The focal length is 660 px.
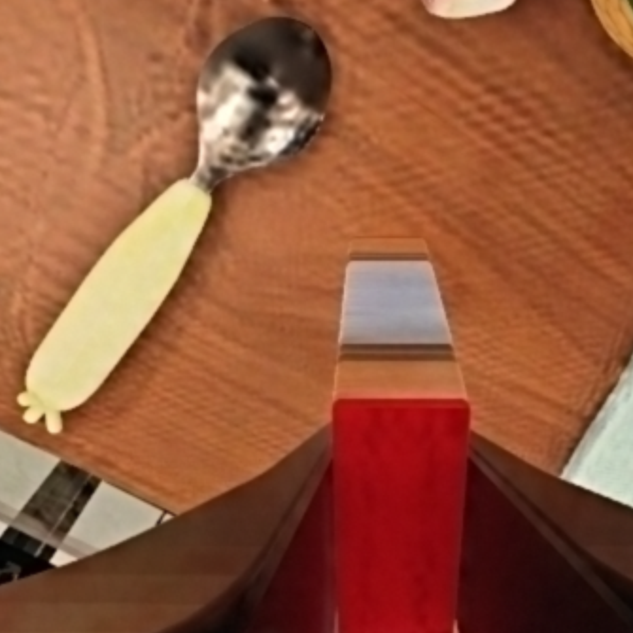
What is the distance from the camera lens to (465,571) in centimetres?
8.2

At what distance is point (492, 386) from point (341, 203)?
0.077 m

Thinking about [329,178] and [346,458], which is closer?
[346,458]

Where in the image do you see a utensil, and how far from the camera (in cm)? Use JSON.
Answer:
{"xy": [250, 85], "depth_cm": 17.4}

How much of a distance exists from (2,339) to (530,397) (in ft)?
0.566

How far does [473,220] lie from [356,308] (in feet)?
0.334

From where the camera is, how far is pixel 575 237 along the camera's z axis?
0.194 metres

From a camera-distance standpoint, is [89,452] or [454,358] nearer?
[454,358]

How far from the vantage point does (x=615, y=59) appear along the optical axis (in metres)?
0.177

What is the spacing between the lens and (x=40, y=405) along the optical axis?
0.216 meters

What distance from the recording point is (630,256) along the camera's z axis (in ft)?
0.638

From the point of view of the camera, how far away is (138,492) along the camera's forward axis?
238mm

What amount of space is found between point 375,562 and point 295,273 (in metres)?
0.129

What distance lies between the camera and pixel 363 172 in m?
0.193

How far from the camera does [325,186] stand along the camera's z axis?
19.5 cm

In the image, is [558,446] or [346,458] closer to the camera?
[346,458]

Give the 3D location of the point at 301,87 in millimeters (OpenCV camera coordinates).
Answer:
(-3, -59, 177)

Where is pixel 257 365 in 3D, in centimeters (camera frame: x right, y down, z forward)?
(-1.9, 1.7, 21.7)
